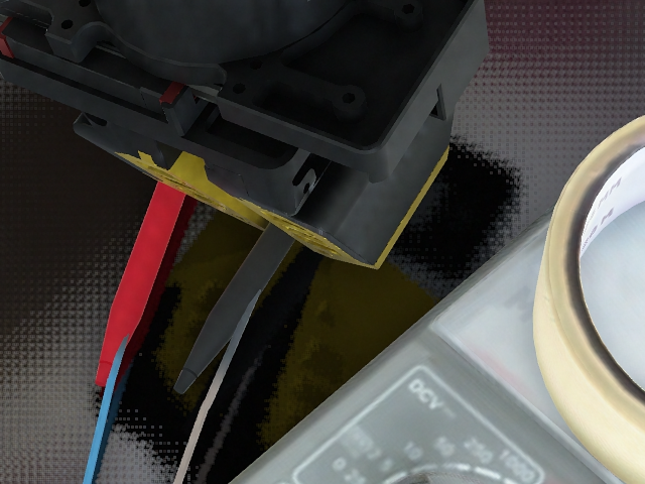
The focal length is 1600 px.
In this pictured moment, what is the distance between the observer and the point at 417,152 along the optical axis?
350 mm

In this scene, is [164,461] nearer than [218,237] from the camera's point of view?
Yes

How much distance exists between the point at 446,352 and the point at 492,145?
0.286 ft

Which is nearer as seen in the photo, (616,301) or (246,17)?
(246,17)

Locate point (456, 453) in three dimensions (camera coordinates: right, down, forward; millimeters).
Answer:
(27, 43, 329)

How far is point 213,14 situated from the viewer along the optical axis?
0.29m

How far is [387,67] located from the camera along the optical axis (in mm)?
297

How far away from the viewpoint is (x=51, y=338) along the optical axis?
38.4cm

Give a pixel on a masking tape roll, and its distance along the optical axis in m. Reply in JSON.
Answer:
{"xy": [589, 205], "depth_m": 0.328}

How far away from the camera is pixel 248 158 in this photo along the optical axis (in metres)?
0.31

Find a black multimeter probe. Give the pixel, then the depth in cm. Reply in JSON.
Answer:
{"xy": [239, 298], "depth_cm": 37.0}

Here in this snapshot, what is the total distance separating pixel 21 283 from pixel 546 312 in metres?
0.14

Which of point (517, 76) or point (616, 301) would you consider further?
point (517, 76)

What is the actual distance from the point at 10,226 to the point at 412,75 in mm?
145

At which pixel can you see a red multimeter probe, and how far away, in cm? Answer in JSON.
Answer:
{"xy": [125, 308], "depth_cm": 37.8}

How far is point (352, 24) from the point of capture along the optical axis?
11.98 inches

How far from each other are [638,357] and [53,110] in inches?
6.75

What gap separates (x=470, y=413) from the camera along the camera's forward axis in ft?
1.09

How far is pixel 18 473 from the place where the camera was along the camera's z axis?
36.4 centimetres

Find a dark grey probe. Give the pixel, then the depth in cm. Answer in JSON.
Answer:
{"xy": [181, 387], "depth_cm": 36.3}

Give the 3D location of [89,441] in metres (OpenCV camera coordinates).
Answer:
(-0.054, 0.046, 0.369)
